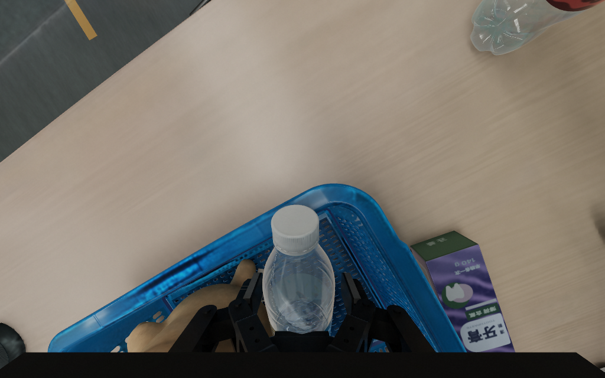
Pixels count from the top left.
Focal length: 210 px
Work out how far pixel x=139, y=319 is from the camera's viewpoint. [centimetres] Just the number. 26.7
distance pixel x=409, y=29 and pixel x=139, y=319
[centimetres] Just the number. 47.2
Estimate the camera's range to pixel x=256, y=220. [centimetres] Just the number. 16.2
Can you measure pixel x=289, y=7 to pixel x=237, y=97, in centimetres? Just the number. 11.2
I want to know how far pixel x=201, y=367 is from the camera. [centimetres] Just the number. 3.1
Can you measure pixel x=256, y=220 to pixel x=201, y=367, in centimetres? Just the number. 13.2
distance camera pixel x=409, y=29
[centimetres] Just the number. 22.1
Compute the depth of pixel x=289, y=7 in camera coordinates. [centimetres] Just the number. 22.7
